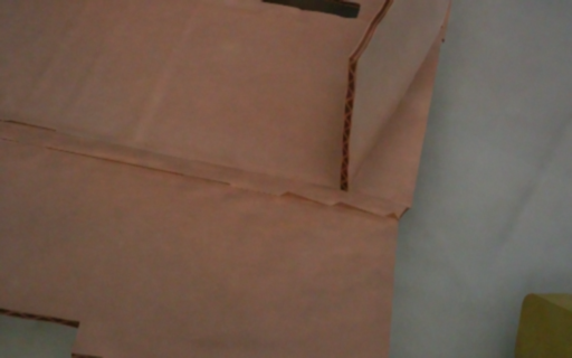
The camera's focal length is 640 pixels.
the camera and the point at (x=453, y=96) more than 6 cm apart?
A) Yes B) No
A
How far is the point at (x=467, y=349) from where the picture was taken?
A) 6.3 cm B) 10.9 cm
B
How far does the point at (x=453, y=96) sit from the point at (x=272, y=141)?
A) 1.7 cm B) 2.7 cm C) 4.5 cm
C
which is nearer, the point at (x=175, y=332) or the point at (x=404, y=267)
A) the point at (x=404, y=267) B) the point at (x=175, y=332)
B
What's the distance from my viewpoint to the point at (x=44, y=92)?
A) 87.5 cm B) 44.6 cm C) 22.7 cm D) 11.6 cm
D
